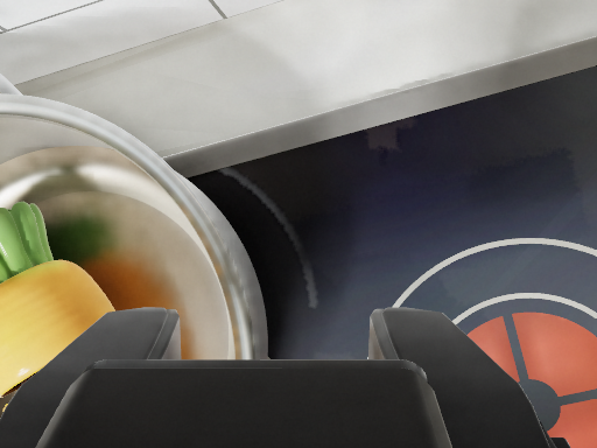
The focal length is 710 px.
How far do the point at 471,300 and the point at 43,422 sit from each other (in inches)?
5.25

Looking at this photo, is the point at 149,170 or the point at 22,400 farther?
the point at 149,170

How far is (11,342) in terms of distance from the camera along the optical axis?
170mm

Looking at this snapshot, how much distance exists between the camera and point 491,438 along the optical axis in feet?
0.267

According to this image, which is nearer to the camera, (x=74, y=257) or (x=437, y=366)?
(x=437, y=366)

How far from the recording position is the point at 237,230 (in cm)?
20.3

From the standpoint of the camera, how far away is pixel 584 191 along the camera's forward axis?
0.618 feet

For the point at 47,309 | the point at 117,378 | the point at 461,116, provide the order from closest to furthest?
the point at 117,378 < the point at 47,309 < the point at 461,116

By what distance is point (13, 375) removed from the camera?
6.69 inches

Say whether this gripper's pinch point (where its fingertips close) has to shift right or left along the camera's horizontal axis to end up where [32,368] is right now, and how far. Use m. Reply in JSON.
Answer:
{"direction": "left", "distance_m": 0.060}

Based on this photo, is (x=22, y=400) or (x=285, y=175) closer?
(x=22, y=400)

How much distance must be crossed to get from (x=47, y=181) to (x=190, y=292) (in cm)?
5.4

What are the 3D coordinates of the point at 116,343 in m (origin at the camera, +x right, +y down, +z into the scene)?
(-0.027, 0.018, 0.105)

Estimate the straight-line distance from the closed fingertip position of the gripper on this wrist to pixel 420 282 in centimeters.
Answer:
7.8

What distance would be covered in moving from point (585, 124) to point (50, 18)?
0.141 metres

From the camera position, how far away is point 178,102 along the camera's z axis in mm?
210

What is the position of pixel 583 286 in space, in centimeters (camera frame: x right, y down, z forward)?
(7.6, 1.7, 18.8)

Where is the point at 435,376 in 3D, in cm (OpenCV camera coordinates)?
(1.8, 2.0, 9.5)

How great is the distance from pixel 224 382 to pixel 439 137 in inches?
6.04

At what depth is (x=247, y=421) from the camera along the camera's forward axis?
47 millimetres

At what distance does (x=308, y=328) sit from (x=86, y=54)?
4.05 inches

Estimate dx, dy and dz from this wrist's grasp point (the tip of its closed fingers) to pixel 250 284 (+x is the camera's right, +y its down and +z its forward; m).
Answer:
(-0.008, -0.009, 0.048)

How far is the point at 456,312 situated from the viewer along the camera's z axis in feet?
0.634

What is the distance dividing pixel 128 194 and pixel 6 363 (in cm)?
5.9

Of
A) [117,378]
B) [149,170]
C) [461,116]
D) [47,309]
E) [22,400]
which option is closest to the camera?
[117,378]

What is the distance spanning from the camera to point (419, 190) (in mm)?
195

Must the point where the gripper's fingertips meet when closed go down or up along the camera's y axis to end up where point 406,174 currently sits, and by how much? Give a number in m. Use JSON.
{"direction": "up", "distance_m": 0.037}
